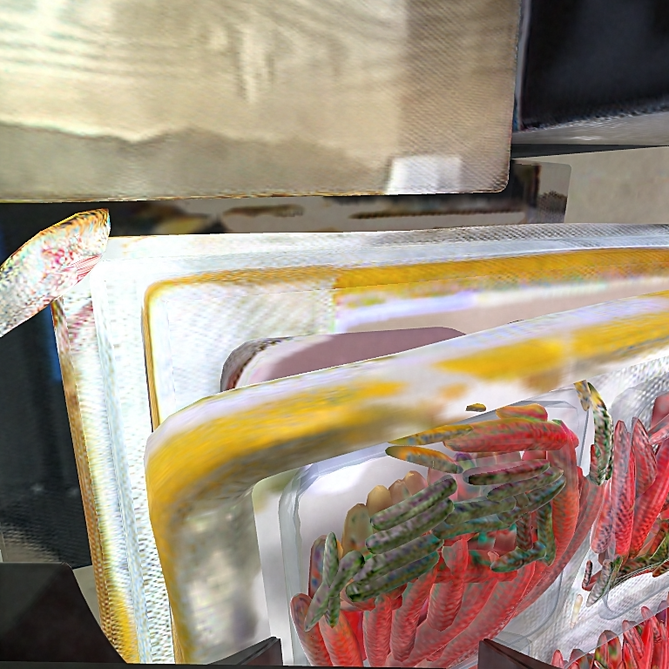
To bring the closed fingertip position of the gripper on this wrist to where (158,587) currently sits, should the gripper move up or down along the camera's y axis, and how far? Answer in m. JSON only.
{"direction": "down", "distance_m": 0.053}

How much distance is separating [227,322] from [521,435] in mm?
124

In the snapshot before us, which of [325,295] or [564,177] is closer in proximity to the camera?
[325,295]

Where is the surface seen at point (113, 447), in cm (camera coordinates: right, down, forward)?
(-11.3, 5.8, 25.0)

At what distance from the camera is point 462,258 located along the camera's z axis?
27.3 cm

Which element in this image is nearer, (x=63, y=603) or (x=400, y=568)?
(x=63, y=603)

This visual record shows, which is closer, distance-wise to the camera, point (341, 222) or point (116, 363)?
point (116, 363)

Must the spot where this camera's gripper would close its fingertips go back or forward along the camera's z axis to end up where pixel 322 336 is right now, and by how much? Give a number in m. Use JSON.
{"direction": "forward", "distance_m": 0.073}

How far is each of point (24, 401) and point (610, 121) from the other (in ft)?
1.513

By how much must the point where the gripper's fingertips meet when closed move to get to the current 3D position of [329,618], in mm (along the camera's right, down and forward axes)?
(-14, -11, -2)

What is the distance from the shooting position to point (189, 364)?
0.206m

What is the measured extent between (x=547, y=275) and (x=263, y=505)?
20.6 centimetres

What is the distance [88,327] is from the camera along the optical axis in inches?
10.83

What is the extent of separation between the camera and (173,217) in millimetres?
400

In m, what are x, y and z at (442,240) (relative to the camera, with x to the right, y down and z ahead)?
(0.078, -0.068, 0.354)

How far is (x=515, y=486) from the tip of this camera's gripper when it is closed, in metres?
0.061

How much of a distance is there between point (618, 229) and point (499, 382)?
362 millimetres

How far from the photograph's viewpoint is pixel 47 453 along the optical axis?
1.336 feet

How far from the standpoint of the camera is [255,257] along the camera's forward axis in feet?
0.838

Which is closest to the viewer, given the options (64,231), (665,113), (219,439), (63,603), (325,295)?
(63,603)

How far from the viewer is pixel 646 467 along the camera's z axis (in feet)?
0.686

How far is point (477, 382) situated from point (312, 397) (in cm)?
4.8

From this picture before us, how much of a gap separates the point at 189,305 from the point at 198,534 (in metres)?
0.104

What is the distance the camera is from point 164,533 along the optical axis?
116mm

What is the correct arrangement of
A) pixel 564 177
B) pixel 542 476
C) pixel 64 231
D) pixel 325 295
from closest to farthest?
pixel 542 476, pixel 325 295, pixel 64 231, pixel 564 177

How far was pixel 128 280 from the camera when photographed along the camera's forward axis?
229mm

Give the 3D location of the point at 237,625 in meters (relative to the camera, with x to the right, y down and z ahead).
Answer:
(-0.026, 0.079, 0.133)
